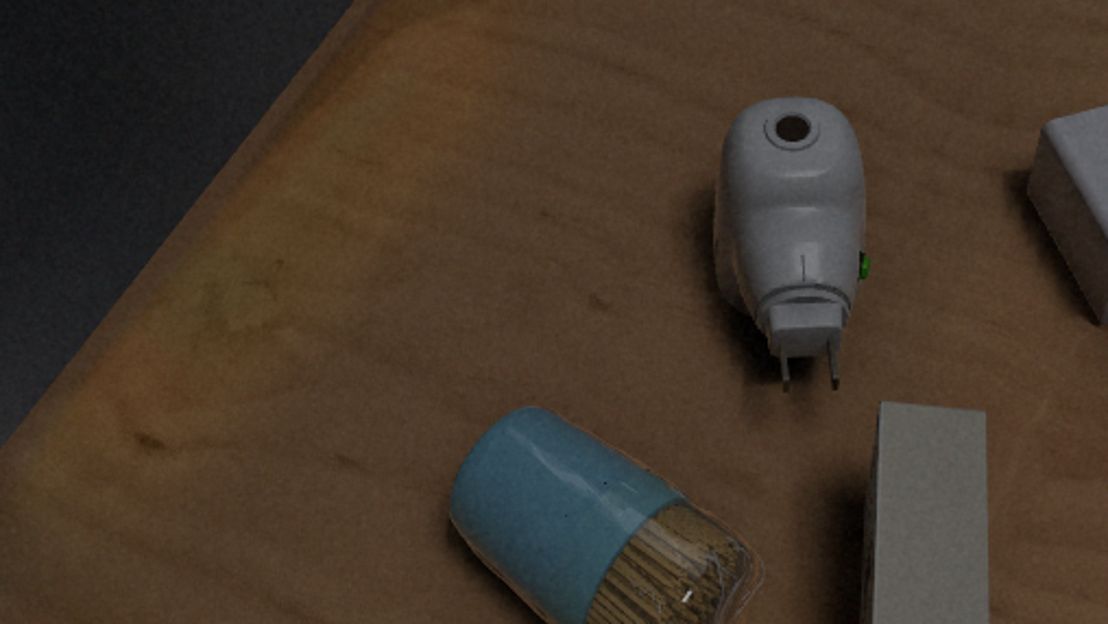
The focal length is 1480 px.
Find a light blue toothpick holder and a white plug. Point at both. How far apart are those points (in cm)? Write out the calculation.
Light blue toothpick holder: pixel (539, 454), depth ≈ 34.6 cm
White plug: pixel (784, 282), depth ≈ 37.0 cm
Offset across the image ≈ 7.1 cm
Depth offset = 37.0 − 34.6 = 2.4 cm
Distance = √(offset across the image² + depth offset²) = √(7.1² + 2.4²) = 7.5 cm
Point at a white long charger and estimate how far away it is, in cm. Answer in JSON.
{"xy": [1096, 206], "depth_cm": 38.7}
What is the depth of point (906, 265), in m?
0.420
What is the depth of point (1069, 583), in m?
0.358
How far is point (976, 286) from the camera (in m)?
0.414
